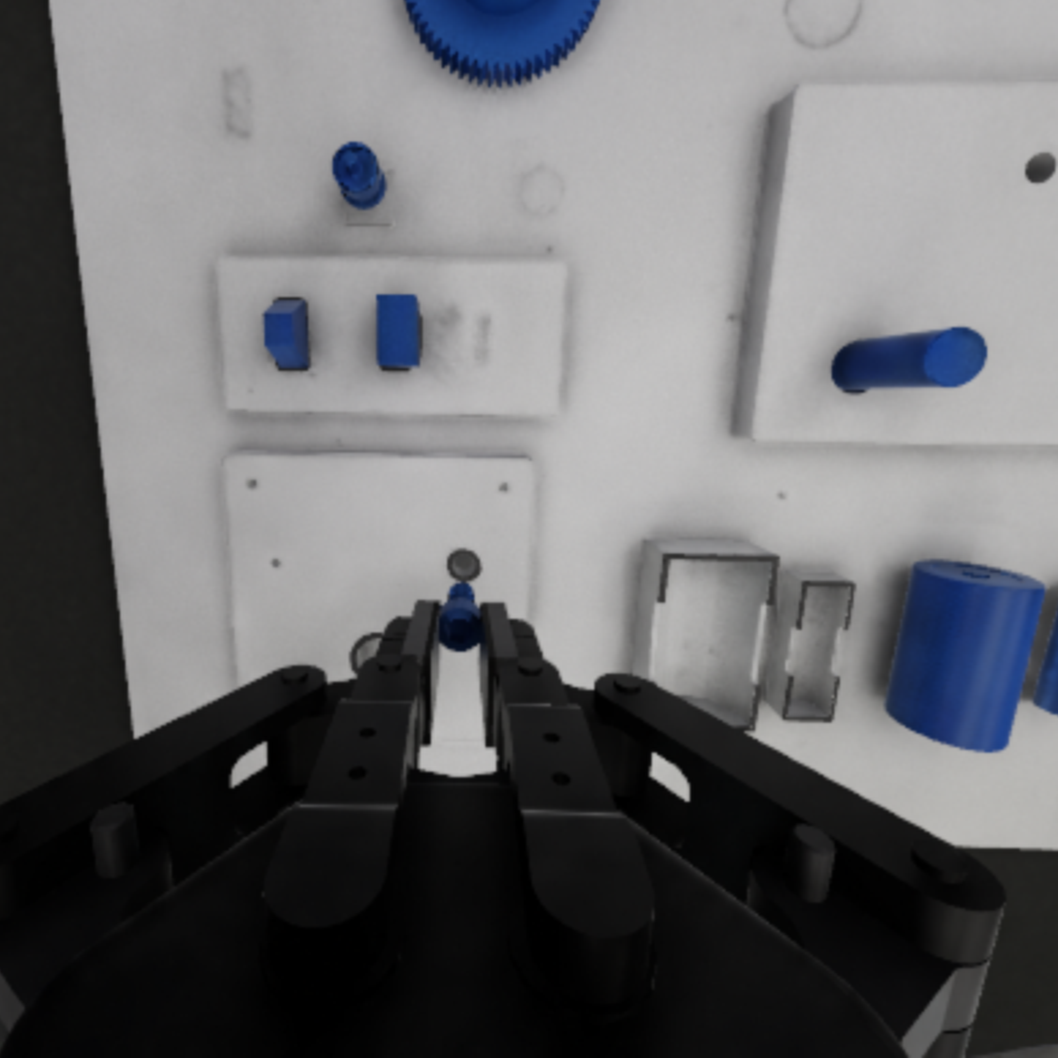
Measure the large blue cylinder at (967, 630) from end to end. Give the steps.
Physical size ≈ 6.3 cm
Edge pixels: (945, 743), (981, 564)
Apparent size = √((981 - 945)² + (743 - 564)²) = 183 px
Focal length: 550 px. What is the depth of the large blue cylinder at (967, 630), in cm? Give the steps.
Distance = focal length · physical size / apparent size = 550 · 6.3 / 183 = 18.9 cm
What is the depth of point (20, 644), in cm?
23.1
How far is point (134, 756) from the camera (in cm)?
8.4
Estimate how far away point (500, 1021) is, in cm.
5.0
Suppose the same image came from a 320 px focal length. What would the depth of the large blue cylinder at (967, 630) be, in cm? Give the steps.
Distance = focal length · physical size / apparent size = 320 · 6.3 / 183 = 11.0 cm
